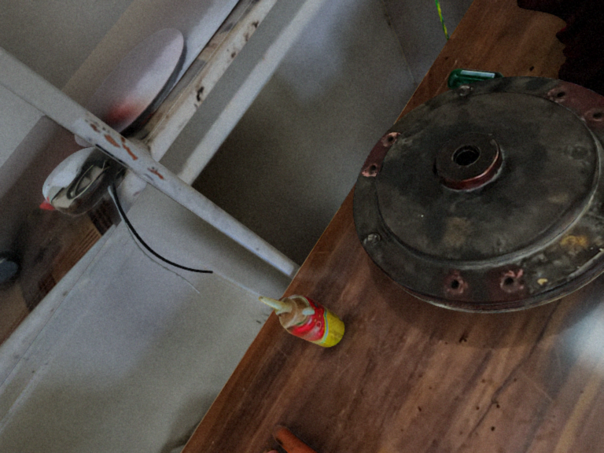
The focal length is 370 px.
depth from camera for the pale pinkish-white disc at (144, 84)
Round it.
Answer: 31 cm.
Is point (333, 239) at a shallower depth than the rounded white gadget at (82, 171)?
Answer: Nope.
Find the depth of the black wire at (163, 259). Round it.
Answer: 29 cm.
Estimate the camera's range to the round dark metal component at (473, 159). Round it.
Answer: 29 cm.
